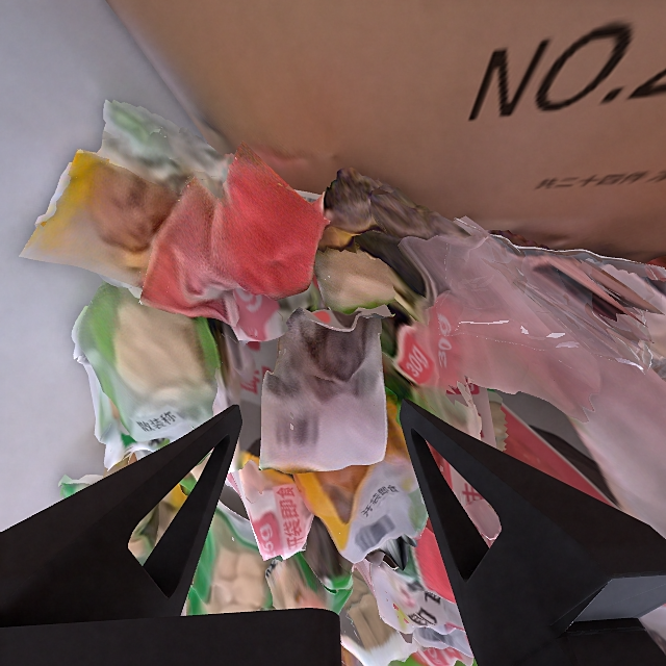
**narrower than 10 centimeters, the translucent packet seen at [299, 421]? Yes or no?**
Yes

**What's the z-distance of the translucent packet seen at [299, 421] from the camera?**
11.6 centimeters

